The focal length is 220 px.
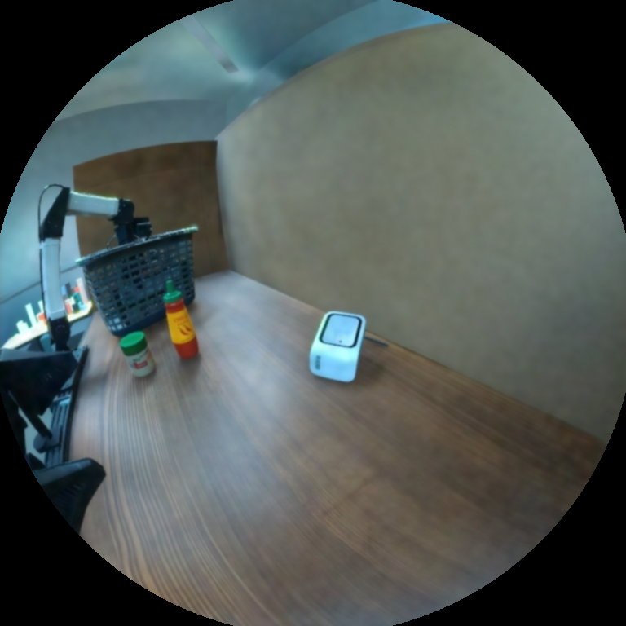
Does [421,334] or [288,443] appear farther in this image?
[421,334]

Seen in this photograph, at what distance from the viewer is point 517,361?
0.292 m

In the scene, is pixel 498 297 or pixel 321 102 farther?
pixel 321 102

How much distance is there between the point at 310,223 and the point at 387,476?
612 mm

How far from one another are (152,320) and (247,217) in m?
0.564

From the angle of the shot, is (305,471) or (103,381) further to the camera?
(103,381)

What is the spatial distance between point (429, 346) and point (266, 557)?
48.3 centimetres

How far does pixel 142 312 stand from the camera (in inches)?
21.39

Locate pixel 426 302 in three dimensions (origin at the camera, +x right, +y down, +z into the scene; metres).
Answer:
(0.237, -0.021, 0.423)

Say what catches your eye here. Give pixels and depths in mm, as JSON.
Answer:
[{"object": "jar", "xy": [138, 366], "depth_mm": 371}, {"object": "plastic basket", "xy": [116, 253], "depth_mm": 419}, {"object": "barcode scanner", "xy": [345, 334], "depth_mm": 459}]

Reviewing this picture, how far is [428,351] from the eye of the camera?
45.4 centimetres

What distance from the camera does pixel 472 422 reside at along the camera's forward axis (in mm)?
279

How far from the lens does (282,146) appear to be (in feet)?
1.838

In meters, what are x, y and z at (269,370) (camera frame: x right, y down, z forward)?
(-0.089, 0.117, 0.436)

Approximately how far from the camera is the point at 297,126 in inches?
19.18

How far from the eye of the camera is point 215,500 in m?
0.191

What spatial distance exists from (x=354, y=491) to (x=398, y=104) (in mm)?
653

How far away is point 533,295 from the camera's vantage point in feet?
0.799
